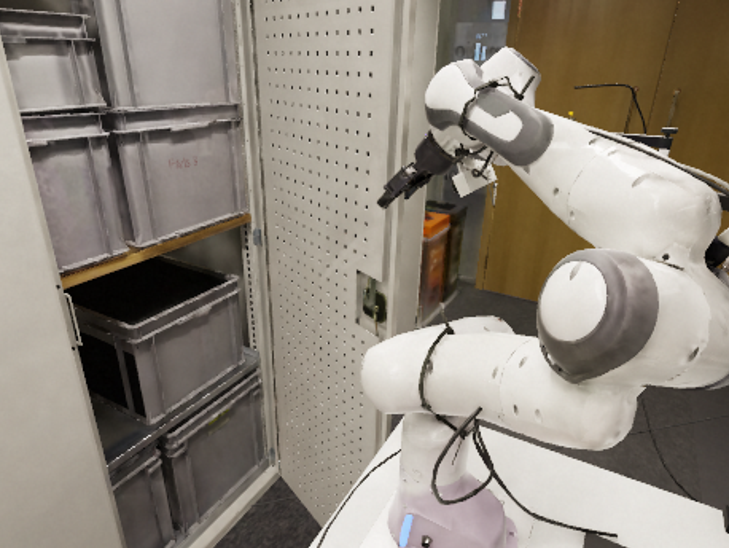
Which one's further back, the surface at column 705, row 206 or the surface at column 134, row 448? -> The surface at column 134, row 448.
How far into the scene is the surface at column 280, row 177, counting from the camera? [cm] -> Approximately 132.0 cm.
Could you estimate how far the surface at column 408, row 15 is from the camera? [cm] -> Approximately 83.0 cm.
Give me the direct distance from the surface at column 134, row 448 to the surface at column 280, row 177. [cm] -> Approximately 83.0 cm.
